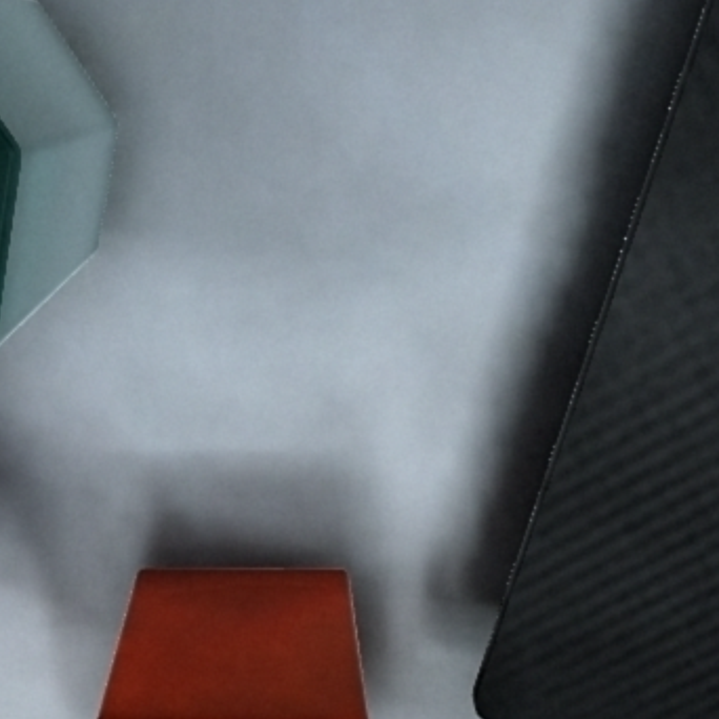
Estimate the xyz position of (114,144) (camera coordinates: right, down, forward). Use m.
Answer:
(-0.028, -0.025, 0.095)

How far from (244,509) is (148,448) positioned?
15mm

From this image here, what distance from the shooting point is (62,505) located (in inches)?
4.34

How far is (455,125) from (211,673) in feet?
0.23

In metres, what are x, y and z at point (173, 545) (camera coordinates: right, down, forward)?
(-0.026, 0.025, 0.113)

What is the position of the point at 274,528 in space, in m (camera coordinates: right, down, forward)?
(-0.012, 0.023, 0.114)

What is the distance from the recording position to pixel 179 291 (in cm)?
10.2

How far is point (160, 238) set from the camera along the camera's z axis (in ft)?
0.33

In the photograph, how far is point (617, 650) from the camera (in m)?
0.11

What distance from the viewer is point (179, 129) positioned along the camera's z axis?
96 millimetres

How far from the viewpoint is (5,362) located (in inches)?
4.07

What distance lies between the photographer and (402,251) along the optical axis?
4.07 inches

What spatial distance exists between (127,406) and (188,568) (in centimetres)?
2.4

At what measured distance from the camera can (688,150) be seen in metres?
0.09

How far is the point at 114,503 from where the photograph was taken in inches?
4.36
